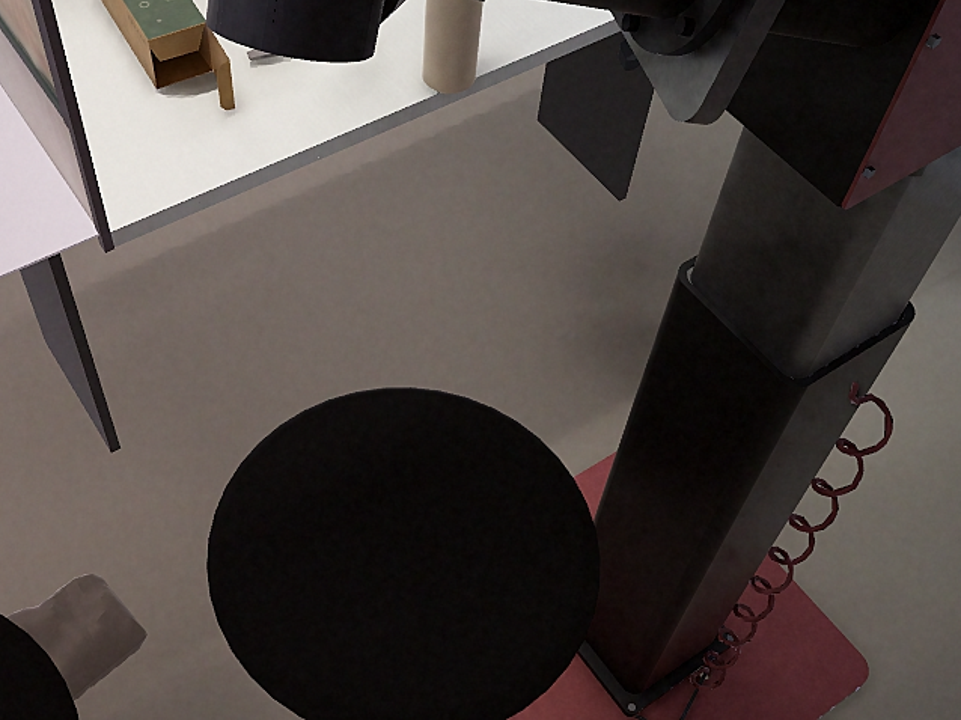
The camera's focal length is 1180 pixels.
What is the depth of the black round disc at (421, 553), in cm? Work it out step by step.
Actual size ≈ 42.2 cm
Edges: (208, 553), (599, 553)
Size in pixels = 599 - 208 = 391 px
Depth = focal length * actual size / size in pixels = 1180 * 42.2 / 391 = 127.4 cm
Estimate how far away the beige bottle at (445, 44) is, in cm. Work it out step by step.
Actual size ≈ 5.6 cm
Edges: (423, 43), (478, 46)
Size in pixels = sqrt((478 - 423)^2 + (46 - 43)^2) = 55 px
Depth = focal length * actual size / size in pixels = 1180 * 5.6 / 55 = 120.1 cm
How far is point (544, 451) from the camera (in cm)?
135.9
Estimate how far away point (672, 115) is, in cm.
62.8
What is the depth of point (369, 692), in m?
1.175
